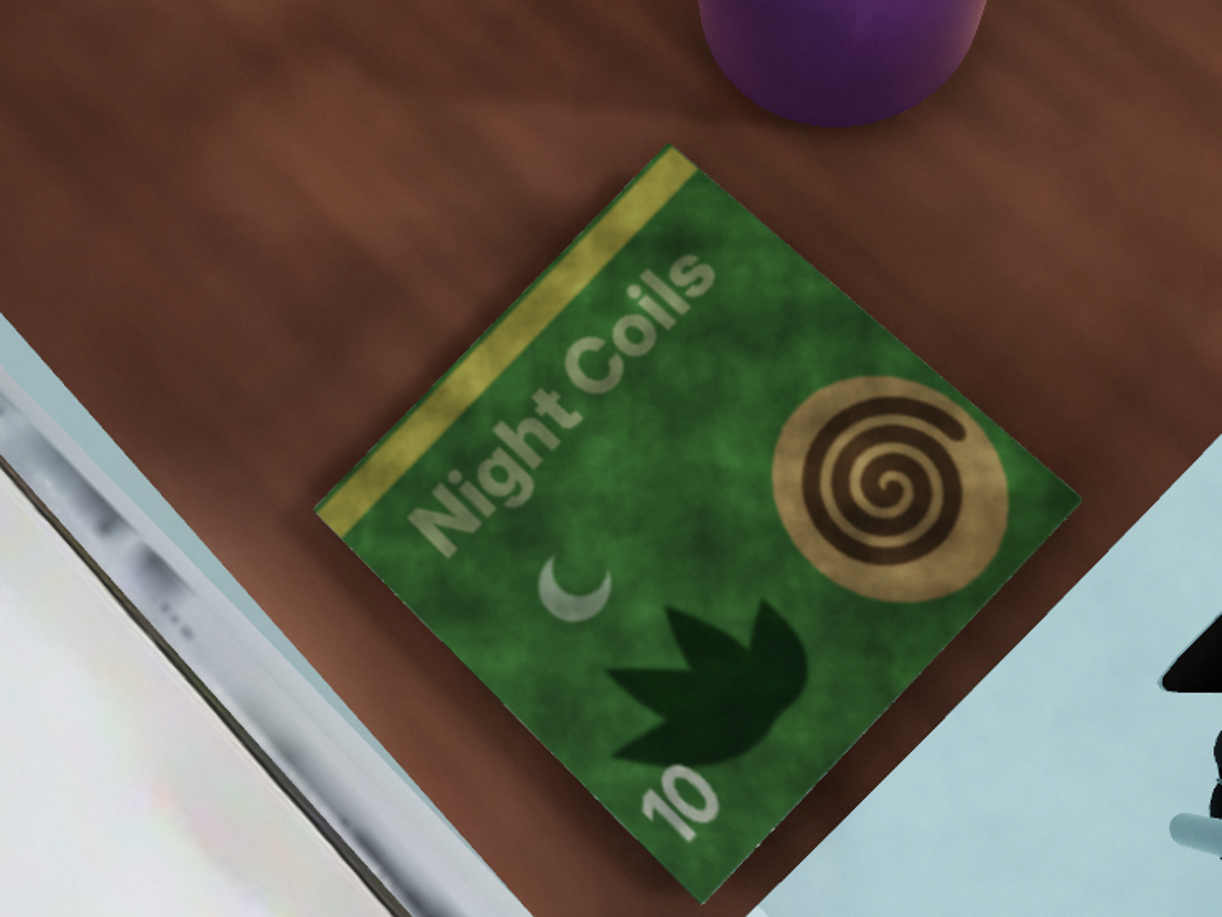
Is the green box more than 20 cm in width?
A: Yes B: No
B
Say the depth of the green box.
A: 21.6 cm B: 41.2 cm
B
